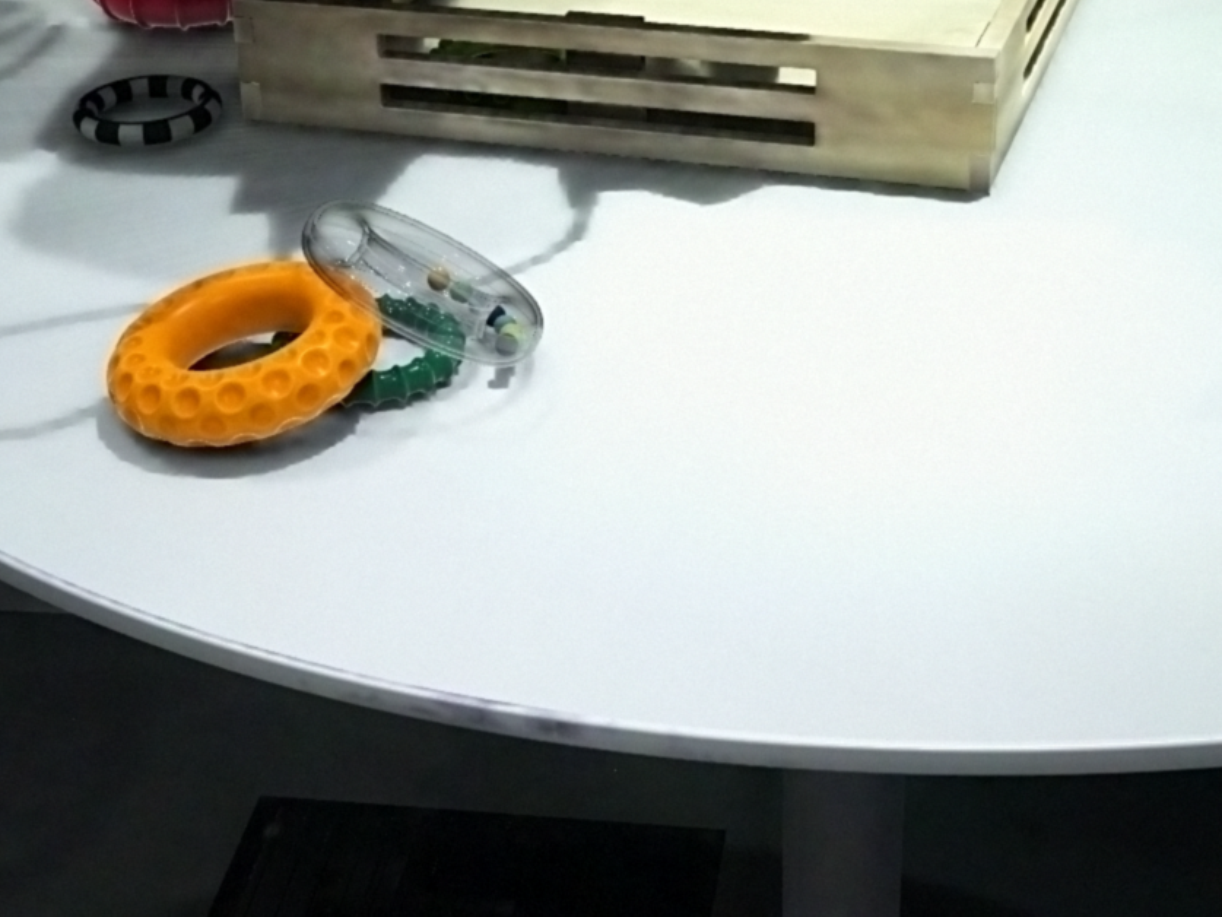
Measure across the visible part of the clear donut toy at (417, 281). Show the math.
Real size ~ 8.2 cm
Opposite edges: (305, 225), (538, 342)
Apparent size = sqrt((538 - 305)**2 + (342 - 225)**2) = 261 px
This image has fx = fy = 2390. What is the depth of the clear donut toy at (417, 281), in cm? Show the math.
Depth = focal length * real size / apparent size = 2390 * 8.2 / 261 = 75.1 cm
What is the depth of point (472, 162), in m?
0.919
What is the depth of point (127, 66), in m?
1.034
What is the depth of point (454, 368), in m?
0.772
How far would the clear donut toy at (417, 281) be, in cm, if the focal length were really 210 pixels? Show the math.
Depth = focal length * real size / apparent size = 210 * 8.2 / 261 = 6.6 cm
